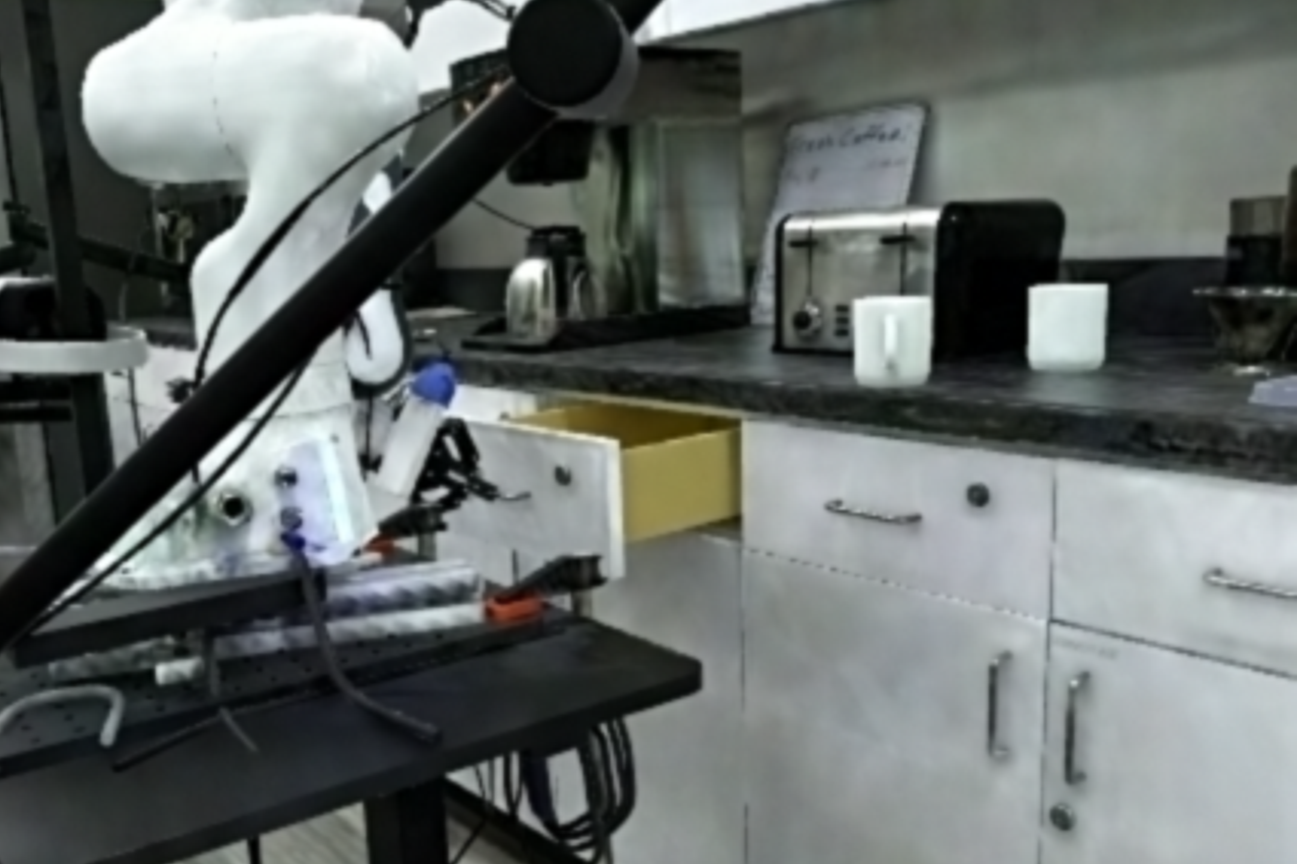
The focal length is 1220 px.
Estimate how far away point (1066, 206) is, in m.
1.712
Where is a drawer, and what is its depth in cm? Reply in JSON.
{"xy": [950, 523], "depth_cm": 123.7}
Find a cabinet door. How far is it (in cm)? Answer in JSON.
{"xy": [865, 786], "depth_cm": 138.5}
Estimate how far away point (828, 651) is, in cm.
139.7
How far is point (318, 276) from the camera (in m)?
0.466
